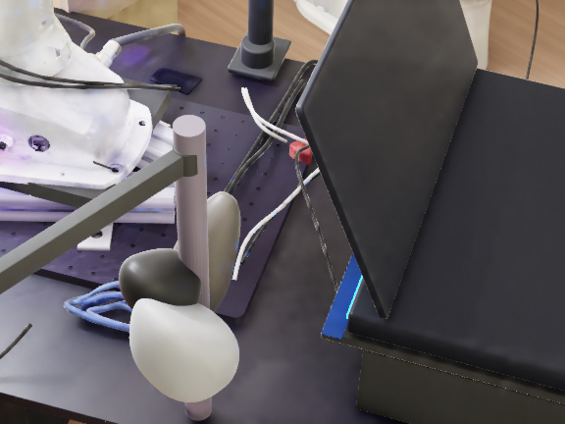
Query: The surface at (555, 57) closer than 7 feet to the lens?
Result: Nope.
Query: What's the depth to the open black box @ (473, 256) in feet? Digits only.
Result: 4.5
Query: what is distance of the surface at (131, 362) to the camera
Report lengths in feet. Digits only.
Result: 4.7
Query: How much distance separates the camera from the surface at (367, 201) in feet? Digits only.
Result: 4.2
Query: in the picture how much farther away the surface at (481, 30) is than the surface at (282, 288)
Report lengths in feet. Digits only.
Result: 4.3
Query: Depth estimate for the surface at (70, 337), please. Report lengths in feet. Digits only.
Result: 4.8
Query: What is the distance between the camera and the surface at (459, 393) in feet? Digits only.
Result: 4.4
